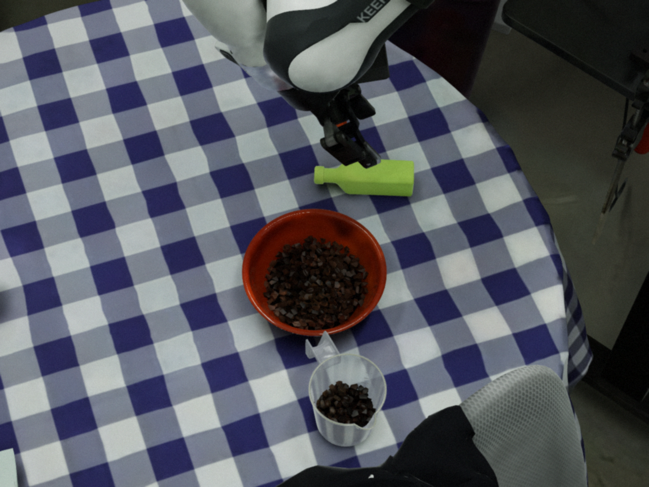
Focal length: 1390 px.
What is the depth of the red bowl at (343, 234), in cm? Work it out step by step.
True size ≈ 16.4 cm
Opposite edges: (241, 272), (386, 272)
Apparent size = 386 − 241 = 145 px
Distance from the camera = focal length × true size / apparent size = 1390 × 16.4 / 145 = 157.2 cm
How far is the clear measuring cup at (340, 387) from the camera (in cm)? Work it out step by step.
True size ≈ 8.3 cm
Opposite edges: (308, 390), (386, 385)
Apparent size = √((386 − 308)² + (390 − 385)²) = 78 px
Distance from the camera = focal length × true size / apparent size = 1390 × 8.3 / 78 = 147.9 cm
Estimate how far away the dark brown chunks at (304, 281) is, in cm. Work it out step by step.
True size ≈ 11.5 cm
Opposite edges: (269, 273), (365, 296)
Apparent size = √((365 − 269)² + (296 − 273)²) = 99 px
Distance from the camera = focal length × true size / apparent size = 1390 × 11.5 / 99 = 161.5 cm
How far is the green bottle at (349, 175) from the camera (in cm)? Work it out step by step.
True size ≈ 12.0 cm
Opposite edges: (314, 174), (413, 178)
Apparent size = √((413 − 314)² + (178 − 174)²) = 99 px
Distance from the camera = focal length × true size / apparent size = 1390 × 12.0 / 99 = 168.5 cm
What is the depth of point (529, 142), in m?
2.633
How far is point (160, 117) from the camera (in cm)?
174.8
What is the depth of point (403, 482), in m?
1.124
